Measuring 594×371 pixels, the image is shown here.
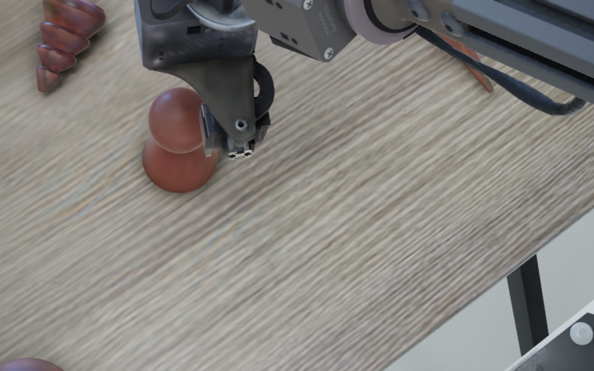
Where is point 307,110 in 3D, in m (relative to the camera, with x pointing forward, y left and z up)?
(0.710, -0.005, 0.040)

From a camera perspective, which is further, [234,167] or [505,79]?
[234,167]

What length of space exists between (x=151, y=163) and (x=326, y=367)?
0.444ft

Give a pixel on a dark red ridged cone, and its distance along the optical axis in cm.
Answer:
(61,28), 68.4 cm

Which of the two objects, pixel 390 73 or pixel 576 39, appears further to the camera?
pixel 390 73

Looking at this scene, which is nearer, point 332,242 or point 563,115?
point 563,115

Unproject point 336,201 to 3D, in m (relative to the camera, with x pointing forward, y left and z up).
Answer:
(0.696, -0.020, -0.008)

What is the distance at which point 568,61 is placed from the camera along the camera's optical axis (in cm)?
36.8

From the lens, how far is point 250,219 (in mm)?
689

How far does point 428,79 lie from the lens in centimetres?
72.1

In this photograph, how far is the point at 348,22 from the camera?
0.416 m

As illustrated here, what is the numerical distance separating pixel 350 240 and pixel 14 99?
0.619 ft

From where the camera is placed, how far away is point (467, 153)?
71.0 cm

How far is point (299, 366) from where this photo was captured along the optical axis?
26.30 inches

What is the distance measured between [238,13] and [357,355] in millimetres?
220

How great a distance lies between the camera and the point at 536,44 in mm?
373

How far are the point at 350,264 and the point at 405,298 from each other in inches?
1.30

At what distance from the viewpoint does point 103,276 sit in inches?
26.54
